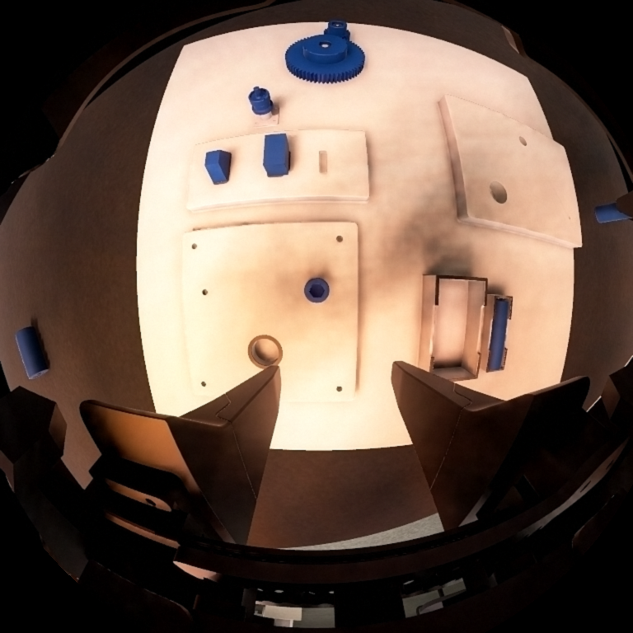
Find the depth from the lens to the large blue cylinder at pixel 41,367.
Roughly 15.7 cm.
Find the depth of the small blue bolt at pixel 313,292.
Roughly 12.7 cm.
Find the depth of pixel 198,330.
Roughly 14.5 cm.
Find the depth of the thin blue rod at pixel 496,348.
Roughly 13.9 cm.
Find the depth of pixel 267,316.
Roughly 14.3 cm.
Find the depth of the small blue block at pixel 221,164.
Roughly 11.8 cm.
